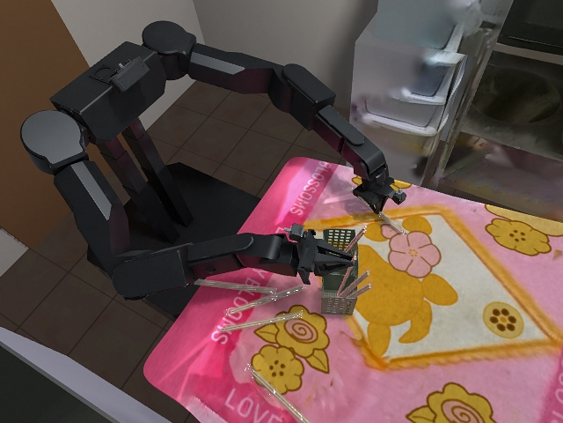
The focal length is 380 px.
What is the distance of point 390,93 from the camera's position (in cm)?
145.6

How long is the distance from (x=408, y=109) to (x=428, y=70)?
0.615 feet

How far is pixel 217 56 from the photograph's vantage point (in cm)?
103.0

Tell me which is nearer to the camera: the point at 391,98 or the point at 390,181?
the point at 390,181

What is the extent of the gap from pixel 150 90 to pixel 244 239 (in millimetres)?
496

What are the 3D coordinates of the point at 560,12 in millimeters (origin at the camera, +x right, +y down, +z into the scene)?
(736, -523, 989)

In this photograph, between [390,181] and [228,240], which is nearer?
[228,240]

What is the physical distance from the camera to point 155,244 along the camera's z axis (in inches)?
62.04

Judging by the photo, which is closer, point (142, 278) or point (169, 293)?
point (142, 278)

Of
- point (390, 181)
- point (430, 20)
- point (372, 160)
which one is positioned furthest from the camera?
point (430, 20)

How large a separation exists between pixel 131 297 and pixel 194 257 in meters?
0.163

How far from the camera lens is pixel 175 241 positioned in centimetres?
157.4

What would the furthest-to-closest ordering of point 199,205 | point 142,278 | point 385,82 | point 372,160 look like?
point 199,205 → point 385,82 → point 372,160 → point 142,278

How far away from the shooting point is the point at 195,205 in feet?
5.485

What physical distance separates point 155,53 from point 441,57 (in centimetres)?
91.9

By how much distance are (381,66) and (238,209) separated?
31.66 inches

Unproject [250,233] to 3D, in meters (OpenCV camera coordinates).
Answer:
(-0.070, 0.050, 0.836)

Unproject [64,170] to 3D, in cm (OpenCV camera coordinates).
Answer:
(-48.4, -9.1, 83.8)

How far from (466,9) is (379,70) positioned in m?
0.333

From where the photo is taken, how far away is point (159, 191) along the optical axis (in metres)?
1.440

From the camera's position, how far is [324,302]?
87.9 centimetres

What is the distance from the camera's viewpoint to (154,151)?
49.98 inches

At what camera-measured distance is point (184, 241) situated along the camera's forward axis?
1569 mm
